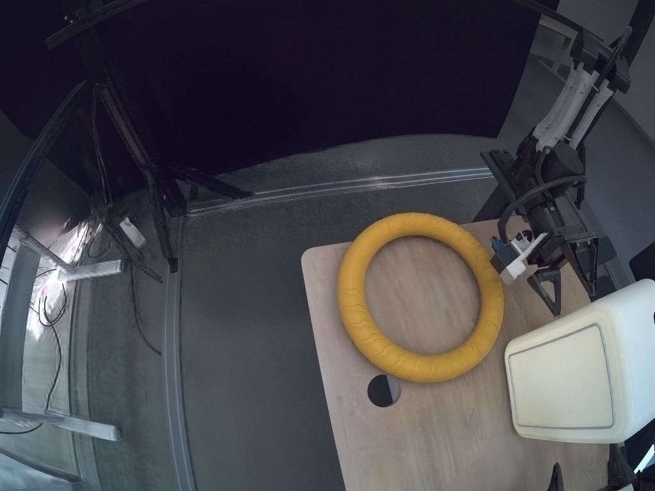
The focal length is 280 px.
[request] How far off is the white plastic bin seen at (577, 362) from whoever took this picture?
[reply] 21.4 centimeters
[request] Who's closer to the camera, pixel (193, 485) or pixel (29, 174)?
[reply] pixel (29, 174)
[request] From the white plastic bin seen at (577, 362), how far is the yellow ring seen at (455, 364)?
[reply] 17.0 centimeters
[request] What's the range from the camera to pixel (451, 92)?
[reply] 129.6 centimeters
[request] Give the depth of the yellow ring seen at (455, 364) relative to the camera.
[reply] 34.3 centimeters
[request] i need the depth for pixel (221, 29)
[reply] 76.5 centimeters
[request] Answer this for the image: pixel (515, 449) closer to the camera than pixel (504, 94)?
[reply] yes
